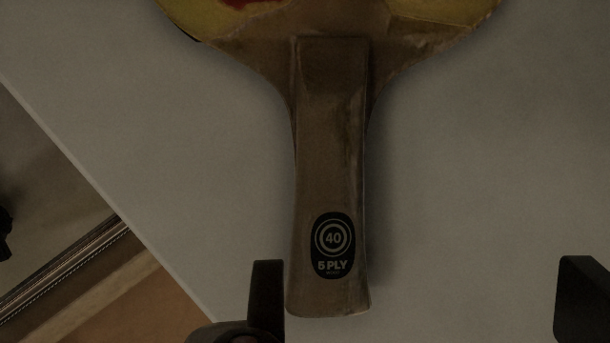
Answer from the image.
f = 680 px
you're the gripper. is the spot at (111, 34) less than 10 cm from your fingertips?
no

quick check: the spot at (425, 165) left or right of the tool tip
My answer: right.

What is the current distance between the fingertips and the spot at (382, 232)?
Approximately 9.9 cm.

